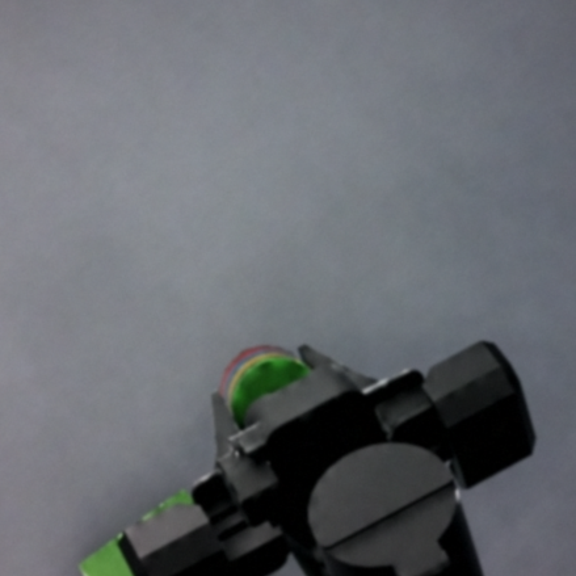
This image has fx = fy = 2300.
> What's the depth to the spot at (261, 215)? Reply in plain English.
Close to 118.1 cm.
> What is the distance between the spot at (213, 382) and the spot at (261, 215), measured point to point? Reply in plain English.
approx 9.0 cm
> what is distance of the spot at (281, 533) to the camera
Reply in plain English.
99.6 cm or so.
